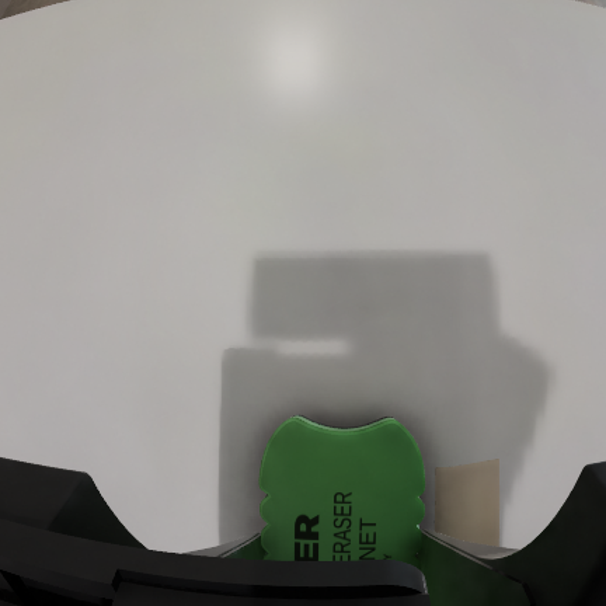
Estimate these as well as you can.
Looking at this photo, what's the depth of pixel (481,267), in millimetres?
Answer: around 175 millimetres
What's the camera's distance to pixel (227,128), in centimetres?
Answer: around 19.9 centimetres
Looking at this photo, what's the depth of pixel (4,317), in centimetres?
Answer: around 18.5 centimetres
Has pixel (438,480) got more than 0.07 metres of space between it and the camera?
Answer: yes
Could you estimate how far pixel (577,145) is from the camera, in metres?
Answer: around 0.186 metres
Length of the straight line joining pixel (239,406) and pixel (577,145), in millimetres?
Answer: around 196 millimetres
